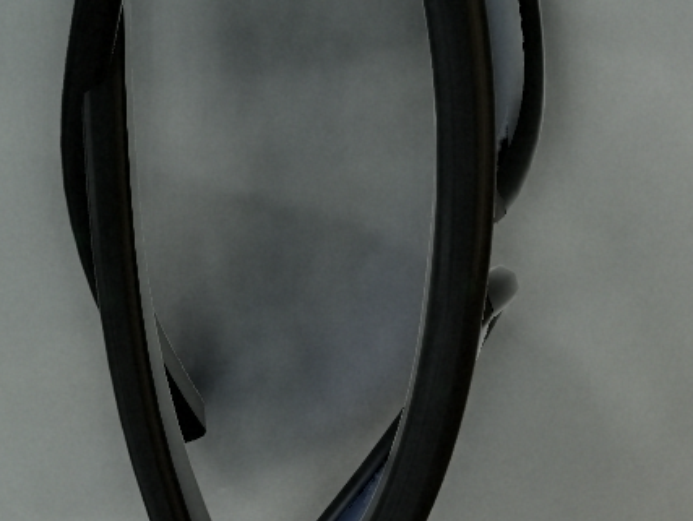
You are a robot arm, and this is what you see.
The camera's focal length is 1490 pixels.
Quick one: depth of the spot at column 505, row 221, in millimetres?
That's 204 millimetres.

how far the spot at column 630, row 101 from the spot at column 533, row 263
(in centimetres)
Around 2.6 centimetres.

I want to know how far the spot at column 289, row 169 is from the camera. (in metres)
Roughly 0.199 metres.

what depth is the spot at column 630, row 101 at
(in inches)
7.7 inches, roughly.

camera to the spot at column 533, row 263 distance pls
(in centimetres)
The camera is 20.7 centimetres from the spot at column 533, row 263.

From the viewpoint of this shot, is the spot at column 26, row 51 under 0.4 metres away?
yes

